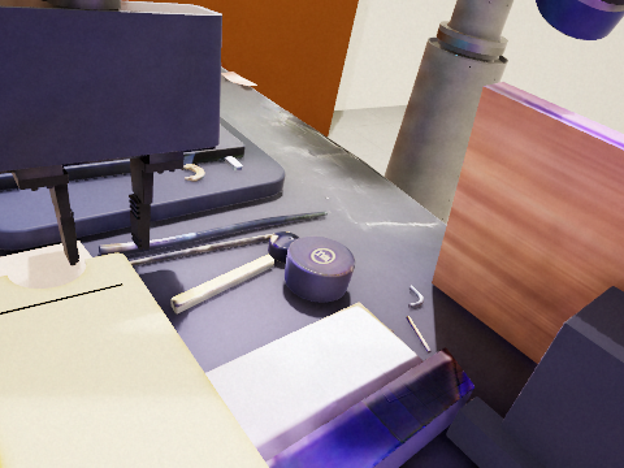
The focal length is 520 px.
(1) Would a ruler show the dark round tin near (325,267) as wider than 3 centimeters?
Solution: Yes.
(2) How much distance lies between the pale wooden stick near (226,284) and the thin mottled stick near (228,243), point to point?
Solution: Roughly 5.3 centimeters.
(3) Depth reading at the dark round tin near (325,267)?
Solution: Estimated at 38.6 centimeters.
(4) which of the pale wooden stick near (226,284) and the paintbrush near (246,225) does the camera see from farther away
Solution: I think the paintbrush.
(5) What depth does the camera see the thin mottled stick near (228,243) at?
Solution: Close to 42.5 centimeters.
